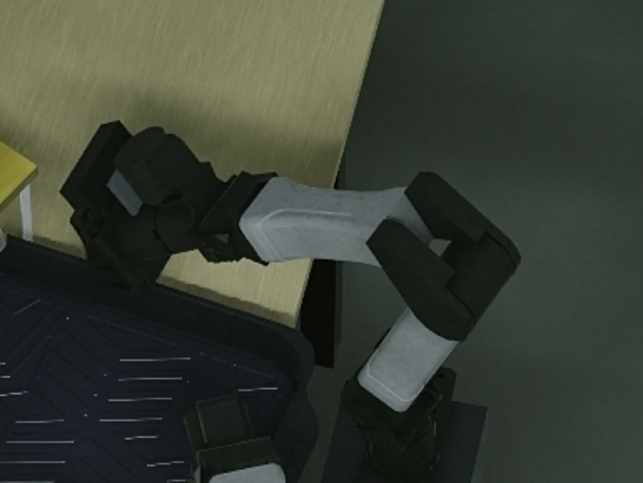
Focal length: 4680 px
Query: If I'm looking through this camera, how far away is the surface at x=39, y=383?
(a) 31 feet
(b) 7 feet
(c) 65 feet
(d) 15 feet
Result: (d)
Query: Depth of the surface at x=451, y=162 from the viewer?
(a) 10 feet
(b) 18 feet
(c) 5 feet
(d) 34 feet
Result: (b)
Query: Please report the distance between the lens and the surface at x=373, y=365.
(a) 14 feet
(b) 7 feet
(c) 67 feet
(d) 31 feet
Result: (a)
